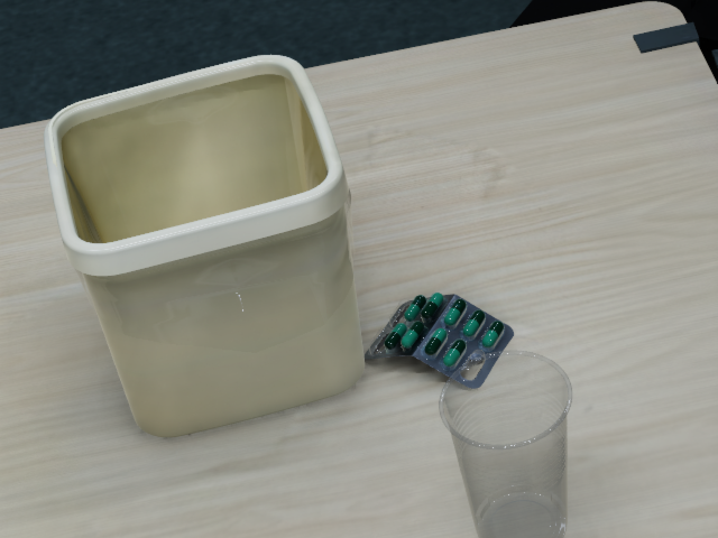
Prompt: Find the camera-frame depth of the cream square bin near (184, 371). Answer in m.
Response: 1.13

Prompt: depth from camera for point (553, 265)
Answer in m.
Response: 1.24

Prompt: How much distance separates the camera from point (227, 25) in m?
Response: 2.63

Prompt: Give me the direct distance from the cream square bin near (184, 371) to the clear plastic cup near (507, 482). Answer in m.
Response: 0.22

